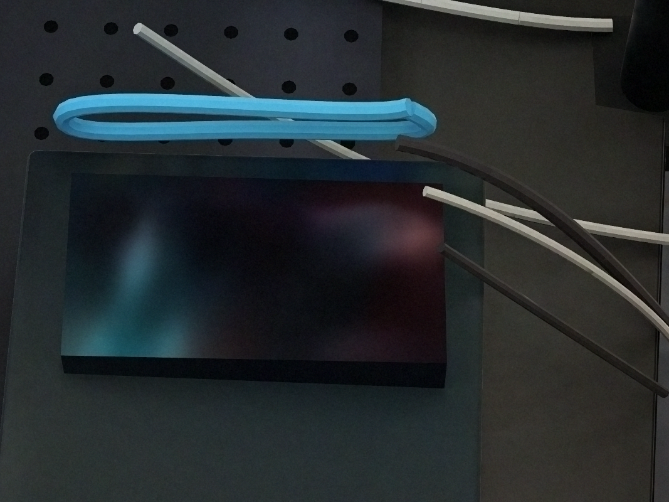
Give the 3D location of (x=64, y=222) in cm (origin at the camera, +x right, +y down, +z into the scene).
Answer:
(-9.9, -1.0, 102.1)

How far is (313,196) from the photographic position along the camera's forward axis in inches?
39.79

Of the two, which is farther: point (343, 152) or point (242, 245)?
point (343, 152)

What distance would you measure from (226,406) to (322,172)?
10.0cm

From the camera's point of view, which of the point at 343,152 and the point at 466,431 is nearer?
the point at 466,431

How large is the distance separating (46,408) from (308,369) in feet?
0.31

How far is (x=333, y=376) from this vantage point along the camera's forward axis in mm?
986

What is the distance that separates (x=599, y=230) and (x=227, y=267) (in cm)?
18.8

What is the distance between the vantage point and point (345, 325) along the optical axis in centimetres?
98.1

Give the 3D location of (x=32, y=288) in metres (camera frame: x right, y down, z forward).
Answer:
(-0.110, 0.014, 1.009)

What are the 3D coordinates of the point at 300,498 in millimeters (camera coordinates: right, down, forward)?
(-12, 87, 973)

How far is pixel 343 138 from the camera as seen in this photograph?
1.01 metres

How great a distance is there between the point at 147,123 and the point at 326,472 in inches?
5.74

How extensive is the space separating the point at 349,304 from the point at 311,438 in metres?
0.05

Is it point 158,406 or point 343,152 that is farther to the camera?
point 343,152

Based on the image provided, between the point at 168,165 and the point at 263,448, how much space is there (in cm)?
11.9

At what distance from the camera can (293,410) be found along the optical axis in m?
0.99

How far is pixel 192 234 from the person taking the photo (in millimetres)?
1002

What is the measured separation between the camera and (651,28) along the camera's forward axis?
1103 millimetres

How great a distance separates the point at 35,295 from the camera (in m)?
1.01

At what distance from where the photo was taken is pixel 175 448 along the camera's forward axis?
982 mm
